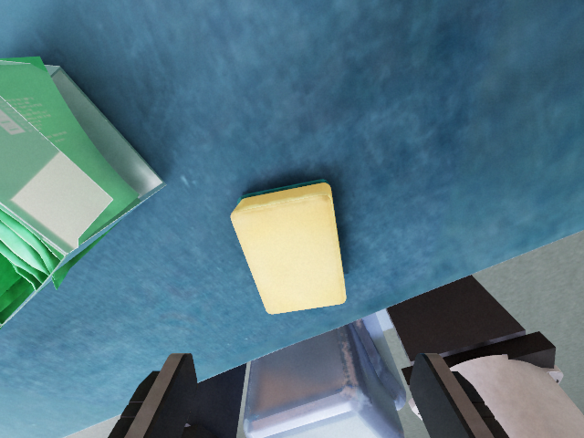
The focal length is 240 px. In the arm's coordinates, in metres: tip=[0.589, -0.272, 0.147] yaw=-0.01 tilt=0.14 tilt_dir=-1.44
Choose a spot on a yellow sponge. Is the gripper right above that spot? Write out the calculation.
Yellow sponge: pixel (285, 250)
Going straight down, the gripper lands at: (295, 236)
Error right in the image ≈ -0.008 m
Error up in the image ≈ -0.012 m
Image right, in the arm's axes = (cos(yaw), sin(yaw)) = (cos(-0.01), sin(-0.01)) = (1.000, -0.010)
Image up, in the arm's axes = (-sin(yaw), cos(yaw)) = (0.010, 1.000)
Move = error right × image right + error up × image up = -0.008 × (1.000, -0.010) + (-0.012) × (0.010, 1.000) = (-0.008, -0.012) m
New position = tip + move = (0.589, -0.272) + (-0.008, -0.012) = (0.581, -0.284) m
Distance to move = √((-0.008)² + (-0.012)²) = 0.014 m
Lined up (within 0.02 m)? 0.014 < 0.02, so yes
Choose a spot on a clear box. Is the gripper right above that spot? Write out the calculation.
Clear box: pixel (52, 179)
Going straight down, the gripper lands at: (295, 236)
Error right in the image ≈ -0.093 m
Error up in the image ≈ 0.068 m
Image right, in the arm's axes = (cos(yaw), sin(yaw)) = (cos(-0.01), sin(-0.01)) = (1.000, -0.010)
Image up, in the arm's axes = (-sin(yaw), cos(yaw)) = (0.010, 1.000)
Move = error right × image right + error up × image up = -0.093 × (1.000, -0.010) + 0.068 × (0.010, 1.000) = (-0.092, 0.069) m
New position = tip + move = (0.589, -0.272) + (-0.092, 0.069) = (0.497, -0.203) m
Distance to move = √((-0.092)² + 0.069²) = 0.115 m
Lined up (within 0.02 m)? 0.115 ≥ 0.02, so no
